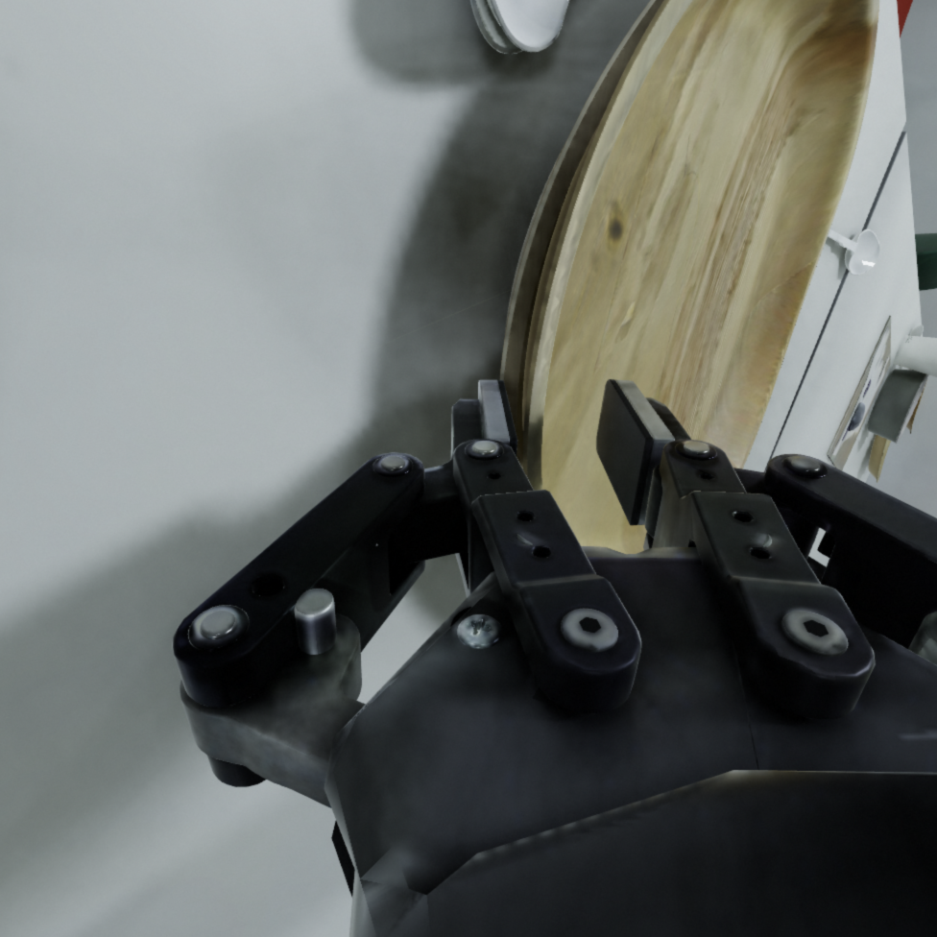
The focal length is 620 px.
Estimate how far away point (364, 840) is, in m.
0.061
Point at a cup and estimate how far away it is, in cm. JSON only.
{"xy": [927, 349], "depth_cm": 109.5}
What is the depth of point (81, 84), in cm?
9.5
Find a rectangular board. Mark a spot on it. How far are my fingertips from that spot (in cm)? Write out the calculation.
Where the fingertips would meet: pixel (549, 411), depth ≈ 16.8 cm
Rectangular board: pixel (871, 376), depth ≈ 94.7 cm
Forward = object depth − fingertip depth = 94.7 − 16.8 = 77.9 cm
Right of the fingertips ≈ 64.3 cm
Down from the fingertips ≈ -11.3 cm
Straight-line distance = √(forward² + right² + down²) = √(77.9² + 64.3² + (-11.3)²) = 101.6 cm
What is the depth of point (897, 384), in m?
1.136
